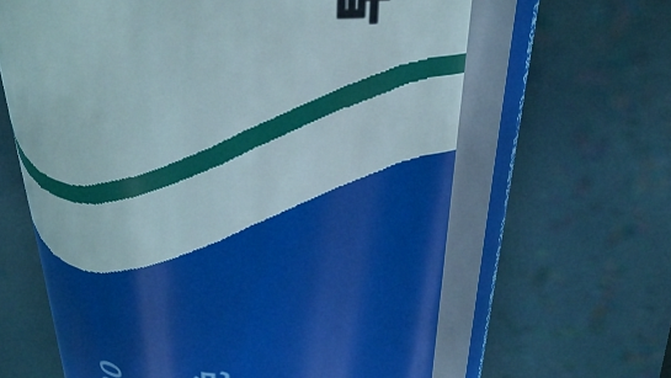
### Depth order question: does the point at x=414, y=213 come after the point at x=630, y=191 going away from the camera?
No.

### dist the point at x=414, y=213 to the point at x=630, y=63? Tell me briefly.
About 3.6 cm apart.

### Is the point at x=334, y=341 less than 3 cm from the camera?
No.

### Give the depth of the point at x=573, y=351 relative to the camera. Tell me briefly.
That's 11.6 cm.

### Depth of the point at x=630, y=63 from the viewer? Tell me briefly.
9.7 cm from the camera.

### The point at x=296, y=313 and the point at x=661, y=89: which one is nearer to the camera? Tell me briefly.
I'd say the point at x=296, y=313.

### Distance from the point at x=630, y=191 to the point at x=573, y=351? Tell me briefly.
It comes to 2.3 cm.

